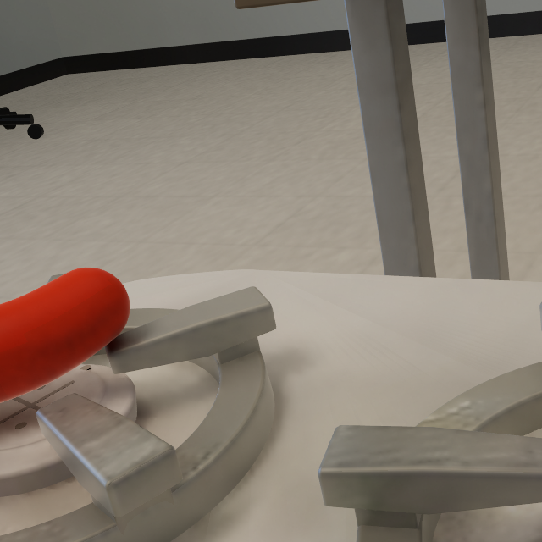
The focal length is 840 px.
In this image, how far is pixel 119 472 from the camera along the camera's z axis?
0.18 meters

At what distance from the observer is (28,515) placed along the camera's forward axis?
0.21 metres

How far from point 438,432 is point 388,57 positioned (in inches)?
16.37

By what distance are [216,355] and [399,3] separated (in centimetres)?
37.4

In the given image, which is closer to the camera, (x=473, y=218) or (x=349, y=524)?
(x=349, y=524)

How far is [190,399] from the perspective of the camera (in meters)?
0.25

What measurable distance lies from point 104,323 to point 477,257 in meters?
0.60

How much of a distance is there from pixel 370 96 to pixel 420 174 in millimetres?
69

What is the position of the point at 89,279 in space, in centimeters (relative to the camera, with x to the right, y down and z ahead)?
(-4.8, 0.2, 23.2)

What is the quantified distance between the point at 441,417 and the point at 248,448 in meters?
0.05

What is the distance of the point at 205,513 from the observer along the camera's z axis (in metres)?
0.20

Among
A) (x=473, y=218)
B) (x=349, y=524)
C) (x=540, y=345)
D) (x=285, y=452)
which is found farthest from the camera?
(x=473, y=218)

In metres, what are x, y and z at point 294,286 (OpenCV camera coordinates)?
(0.009, 0.006, 0.316)

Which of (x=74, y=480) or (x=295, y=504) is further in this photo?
(x=74, y=480)

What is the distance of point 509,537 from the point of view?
0.17m

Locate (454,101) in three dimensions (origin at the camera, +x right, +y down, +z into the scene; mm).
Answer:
(163, -151, 731)

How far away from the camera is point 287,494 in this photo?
7.94 inches

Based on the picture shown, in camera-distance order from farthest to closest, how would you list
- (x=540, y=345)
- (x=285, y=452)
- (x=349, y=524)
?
(x=540, y=345), (x=285, y=452), (x=349, y=524)

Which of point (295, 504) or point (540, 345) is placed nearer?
point (295, 504)

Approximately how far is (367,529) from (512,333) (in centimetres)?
10.5

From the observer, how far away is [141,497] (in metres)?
0.18

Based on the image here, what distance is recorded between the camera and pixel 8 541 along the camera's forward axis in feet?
0.62

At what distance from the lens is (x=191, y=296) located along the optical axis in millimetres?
326
